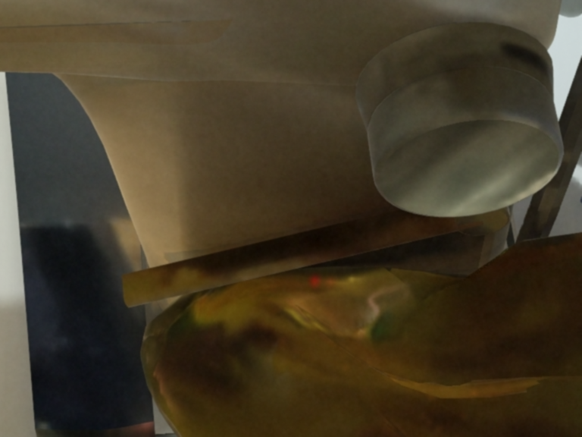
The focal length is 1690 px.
Q: how far between the thin brown bar at (x=214, y=267) and the short cylindrical knob at (x=498, y=119)
I need it in inches. Return JSON.
A: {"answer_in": 4.5}
Q: Judging by the image, how wide do you think the short cylindrical knob at (x=498, y=119) is, in inches? Return JSON.
A: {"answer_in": 1.9}
Q: i need the depth for the short cylindrical knob at (x=498, y=119)
I need it in inches. Return JSON.
A: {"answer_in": 16.4}
Q: Say the depth of the thin brown bar at (x=214, y=267). I need it in inches. Return JSON.
A: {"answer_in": 19.5}
